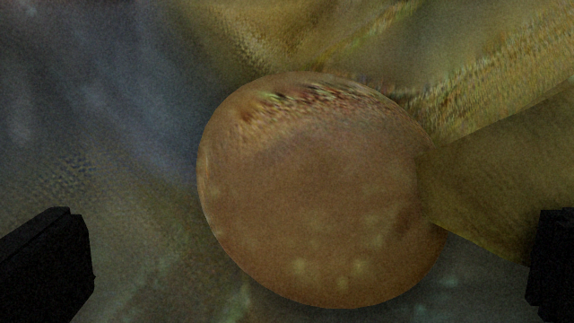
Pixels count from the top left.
[request] What distance is the spot at pixel (x=84, y=100) from the camera at?
[reply] 4.5 inches.
[request] How much is the distance from the spot at pixel (x=195, y=40) to the spot at pixel (x=343, y=225)?
[reply] 2.5 inches.
[request] What is the depth value of the spot at pixel (x=195, y=40)?
[reply] 4.2 inches.
[request] I want to know how far the spot at pixel (x=97, y=44) is from the camera.
[reply] 4.4 inches.
[request] Along the camera's depth axis, how much farther is the spot at pixel (x=55, y=42) than the spot at pixel (x=343, y=225)?
[reply] 1.5 inches.
[request] Are the camera and the spot at pixel (x=12, y=73) separated by more than 3 inches? (Y/N)
[reply] Y.
[request] Check: the spot at pixel (x=108, y=120) nearer than 3 inches to camera? (Y/N)
[reply] N.
